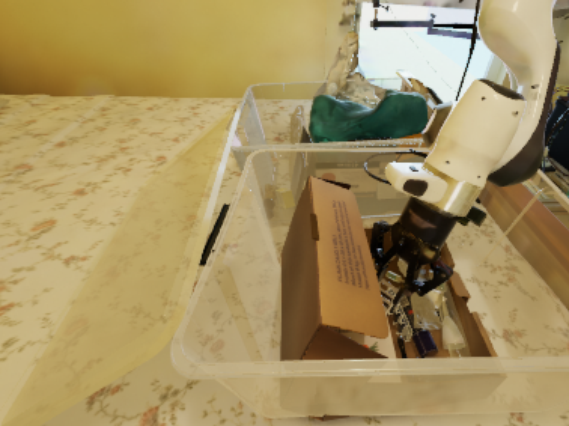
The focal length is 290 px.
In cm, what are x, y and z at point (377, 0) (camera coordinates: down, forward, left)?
(-77.5, 88.5, -34.6)

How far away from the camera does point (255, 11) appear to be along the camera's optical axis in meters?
1.292

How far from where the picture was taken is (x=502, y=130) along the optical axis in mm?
292

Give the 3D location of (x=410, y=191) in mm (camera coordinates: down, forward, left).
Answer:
(-31, 354, -173)

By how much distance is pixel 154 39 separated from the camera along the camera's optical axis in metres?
1.465

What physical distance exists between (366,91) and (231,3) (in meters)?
0.908

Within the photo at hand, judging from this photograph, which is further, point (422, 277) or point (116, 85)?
point (116, 85)

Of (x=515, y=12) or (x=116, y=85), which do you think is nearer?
(x=515, y=12)

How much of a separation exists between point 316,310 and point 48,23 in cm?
190.7

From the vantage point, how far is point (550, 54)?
13.47 inches

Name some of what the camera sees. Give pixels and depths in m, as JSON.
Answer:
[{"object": "translucent plastic bag", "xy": [420, 306], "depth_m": 0.504}, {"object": "clear crate lid", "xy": [119, 325], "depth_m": 0.424}, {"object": "grey plastic bag", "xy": [372, 98], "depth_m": 0.820}]

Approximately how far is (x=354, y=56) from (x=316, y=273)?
2.544 feet

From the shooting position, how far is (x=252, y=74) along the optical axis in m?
1.514

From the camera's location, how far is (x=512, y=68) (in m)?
0.397

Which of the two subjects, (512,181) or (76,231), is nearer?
(512,181)

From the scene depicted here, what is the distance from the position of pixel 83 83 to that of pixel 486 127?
6.526ft

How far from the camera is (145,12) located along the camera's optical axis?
138.1 centimetres

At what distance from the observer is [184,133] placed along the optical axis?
114.1cm
